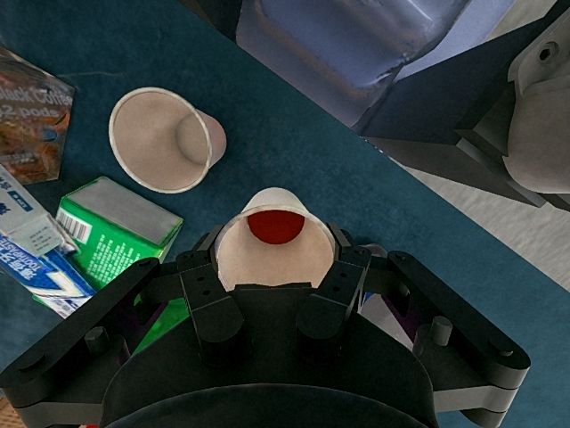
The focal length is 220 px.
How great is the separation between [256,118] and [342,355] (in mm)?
222

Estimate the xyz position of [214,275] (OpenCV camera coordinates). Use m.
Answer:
(-0.027, 0.024, 0.085)

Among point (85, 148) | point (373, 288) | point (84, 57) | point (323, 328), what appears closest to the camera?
point (323, 328)

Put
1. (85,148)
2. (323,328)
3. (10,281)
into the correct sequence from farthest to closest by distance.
1. (10,281)
2. (85,148)
3. (323,328)

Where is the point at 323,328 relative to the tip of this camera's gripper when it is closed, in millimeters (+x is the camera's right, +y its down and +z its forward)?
(16, 14, -98)

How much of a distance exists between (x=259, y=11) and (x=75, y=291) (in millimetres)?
421

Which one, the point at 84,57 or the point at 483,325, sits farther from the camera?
the point at 84,57

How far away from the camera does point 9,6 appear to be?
19.7 cm

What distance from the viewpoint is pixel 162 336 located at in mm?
67

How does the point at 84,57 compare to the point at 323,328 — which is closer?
the point at 323,328

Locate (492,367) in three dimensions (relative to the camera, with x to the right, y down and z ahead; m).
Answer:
(0.054, 0.040, 0.057)

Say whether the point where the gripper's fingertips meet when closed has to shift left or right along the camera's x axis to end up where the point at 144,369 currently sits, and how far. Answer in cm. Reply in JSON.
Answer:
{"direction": "left", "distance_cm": 3.0}

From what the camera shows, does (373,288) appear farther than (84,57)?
No

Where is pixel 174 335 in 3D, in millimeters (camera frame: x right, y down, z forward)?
(-33, 37, 67)

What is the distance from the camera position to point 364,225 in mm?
271

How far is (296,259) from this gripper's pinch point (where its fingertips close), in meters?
0.036

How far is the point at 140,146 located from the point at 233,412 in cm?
20.9

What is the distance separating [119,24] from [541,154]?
393mm

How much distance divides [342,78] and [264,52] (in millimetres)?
138

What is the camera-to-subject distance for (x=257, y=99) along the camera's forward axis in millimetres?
222

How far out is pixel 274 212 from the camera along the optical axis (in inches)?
7.73

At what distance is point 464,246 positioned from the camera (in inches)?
11.06

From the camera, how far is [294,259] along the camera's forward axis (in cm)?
18.1

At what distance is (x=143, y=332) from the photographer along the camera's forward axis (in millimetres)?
93

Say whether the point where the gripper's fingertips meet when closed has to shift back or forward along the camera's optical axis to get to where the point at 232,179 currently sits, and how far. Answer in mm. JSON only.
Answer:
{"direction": "forward", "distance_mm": 96}

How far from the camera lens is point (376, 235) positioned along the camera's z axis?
27.6cm

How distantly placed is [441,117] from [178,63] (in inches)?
12.40
